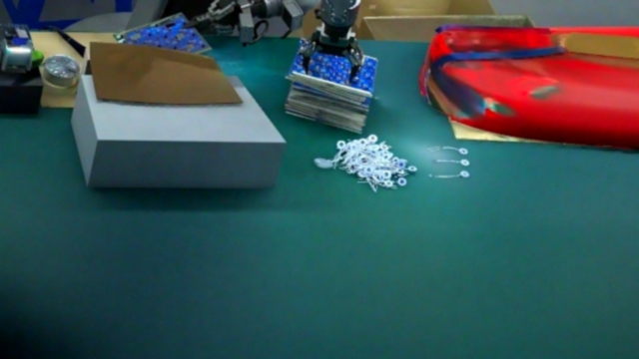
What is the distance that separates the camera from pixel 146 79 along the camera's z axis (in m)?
4.215

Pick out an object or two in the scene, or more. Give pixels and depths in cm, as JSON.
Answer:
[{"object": "red container", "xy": [507, 87], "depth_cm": 455.6}, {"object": "pale yellow board", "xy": [469, 134], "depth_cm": 454.2}, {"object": "round tin", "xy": [57, 71], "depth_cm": 430.4}, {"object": "fume extractor", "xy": [152, 105], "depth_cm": 417.3}, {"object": "black soldering iron", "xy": [82, 51], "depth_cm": 441.4}]

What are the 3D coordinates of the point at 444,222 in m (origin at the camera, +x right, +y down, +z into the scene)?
(0.253, 0.088, 4.306)

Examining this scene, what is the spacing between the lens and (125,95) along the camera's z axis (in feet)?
13.660

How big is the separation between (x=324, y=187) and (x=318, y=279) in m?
0.275

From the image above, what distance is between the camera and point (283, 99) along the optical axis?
448.8 centimetres

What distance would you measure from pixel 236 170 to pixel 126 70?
0.295 metres

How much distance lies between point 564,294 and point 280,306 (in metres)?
0.601

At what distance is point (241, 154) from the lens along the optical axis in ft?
13.696

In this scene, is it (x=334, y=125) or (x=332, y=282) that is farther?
(x=334, y=125)

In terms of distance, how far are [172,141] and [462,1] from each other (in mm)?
1528

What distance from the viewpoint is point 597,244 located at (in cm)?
436.7

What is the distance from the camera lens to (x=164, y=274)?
3999 mm

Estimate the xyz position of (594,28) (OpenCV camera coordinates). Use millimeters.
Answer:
(622, -342, 4822)

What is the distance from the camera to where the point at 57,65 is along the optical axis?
4318 mm

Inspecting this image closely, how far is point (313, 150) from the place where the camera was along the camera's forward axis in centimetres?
438.3

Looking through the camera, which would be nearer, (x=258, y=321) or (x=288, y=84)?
(x=258, y=321)

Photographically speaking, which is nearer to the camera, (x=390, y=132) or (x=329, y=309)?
(x=329, y=309)
